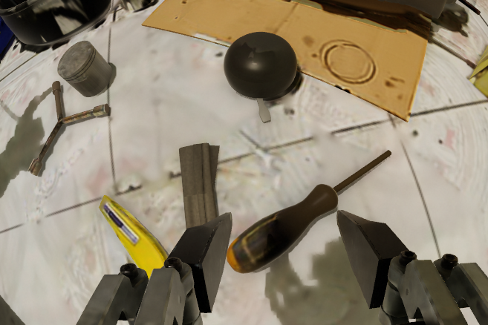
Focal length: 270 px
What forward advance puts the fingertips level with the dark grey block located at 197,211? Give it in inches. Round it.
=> around 4 in
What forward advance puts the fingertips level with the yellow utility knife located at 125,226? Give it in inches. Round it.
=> around 3 in
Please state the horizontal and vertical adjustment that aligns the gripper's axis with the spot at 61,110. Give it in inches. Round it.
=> left: 11 in / up: 3 in
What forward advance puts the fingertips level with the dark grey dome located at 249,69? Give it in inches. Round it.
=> around 6 in
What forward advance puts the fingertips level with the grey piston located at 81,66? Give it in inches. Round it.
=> around 5 in
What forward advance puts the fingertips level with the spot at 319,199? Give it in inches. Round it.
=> around 4 in
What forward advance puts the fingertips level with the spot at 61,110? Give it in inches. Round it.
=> around 6 in
